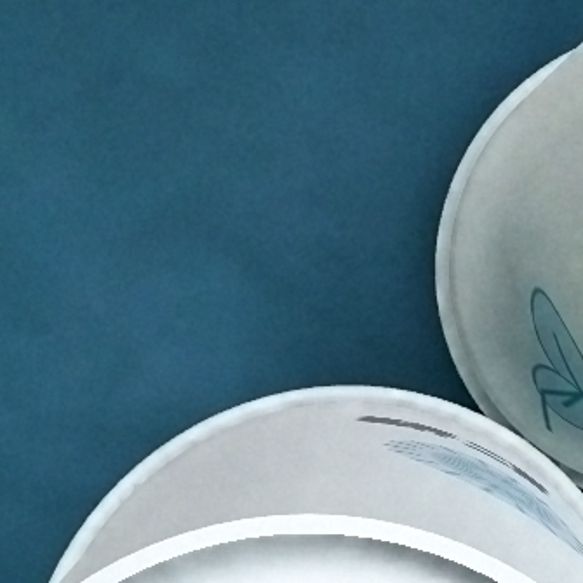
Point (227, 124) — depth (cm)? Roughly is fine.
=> 24 cm
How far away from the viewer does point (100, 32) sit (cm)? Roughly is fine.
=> 24 cm
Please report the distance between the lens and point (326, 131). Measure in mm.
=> 237 mm
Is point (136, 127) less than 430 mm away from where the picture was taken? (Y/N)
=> Y
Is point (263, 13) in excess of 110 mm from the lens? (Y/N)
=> Y
